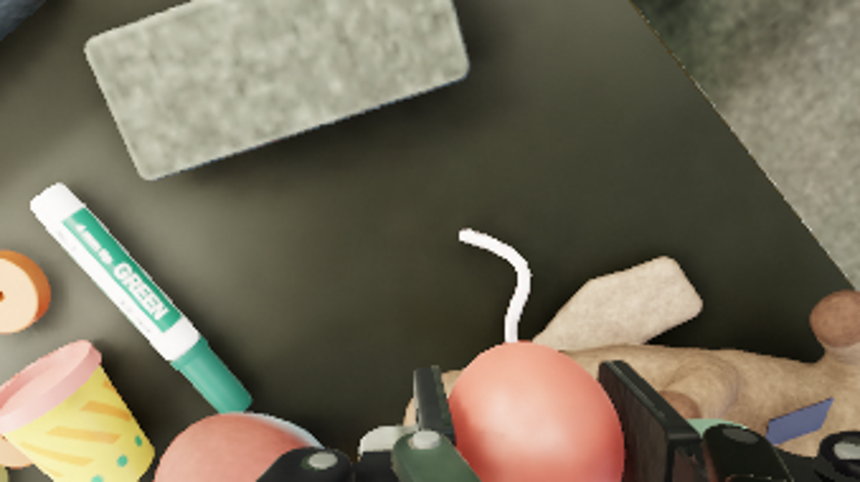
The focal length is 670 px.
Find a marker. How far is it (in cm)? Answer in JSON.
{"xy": [79, 227], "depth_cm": 27.3}
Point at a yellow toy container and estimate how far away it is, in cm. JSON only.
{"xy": [90, 445], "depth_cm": 27.9}
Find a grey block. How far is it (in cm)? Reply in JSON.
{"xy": [305, 21], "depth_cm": 23.2}
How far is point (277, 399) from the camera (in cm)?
31.5
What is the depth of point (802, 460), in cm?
12.1
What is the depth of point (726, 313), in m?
0.297
